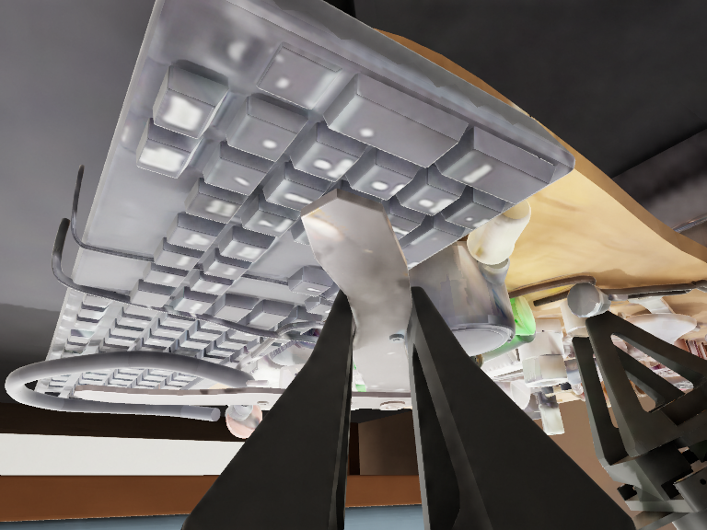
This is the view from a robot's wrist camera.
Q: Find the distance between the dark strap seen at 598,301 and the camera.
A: 0.271m
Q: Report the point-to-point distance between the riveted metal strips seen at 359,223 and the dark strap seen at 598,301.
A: 0.233m
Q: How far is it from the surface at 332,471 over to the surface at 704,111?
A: 0.595m
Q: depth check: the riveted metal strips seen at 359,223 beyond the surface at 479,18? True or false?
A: False
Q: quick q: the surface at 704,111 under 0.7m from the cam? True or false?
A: True
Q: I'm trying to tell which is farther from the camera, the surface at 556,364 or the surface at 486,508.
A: The surface at 556,364
